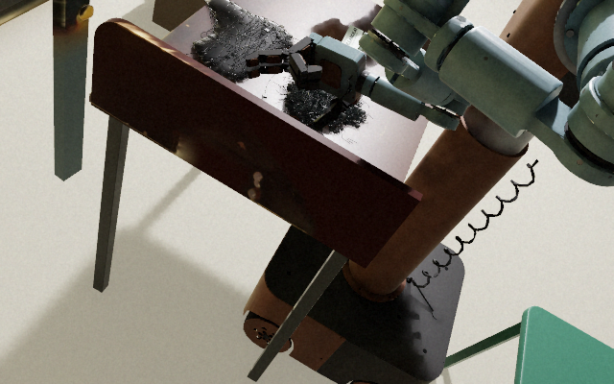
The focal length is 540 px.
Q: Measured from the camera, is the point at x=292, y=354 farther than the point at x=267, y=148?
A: yes
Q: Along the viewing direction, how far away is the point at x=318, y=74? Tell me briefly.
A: 93.3 cm from the camera.
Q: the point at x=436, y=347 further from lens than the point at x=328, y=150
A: yes
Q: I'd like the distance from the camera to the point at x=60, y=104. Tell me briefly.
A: The camera is 143.1 cm from the point at x=60, y=104.
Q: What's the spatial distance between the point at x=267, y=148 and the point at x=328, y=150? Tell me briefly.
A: 10.6 cm or so.
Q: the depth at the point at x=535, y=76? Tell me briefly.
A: Roughly 61.8 cm.
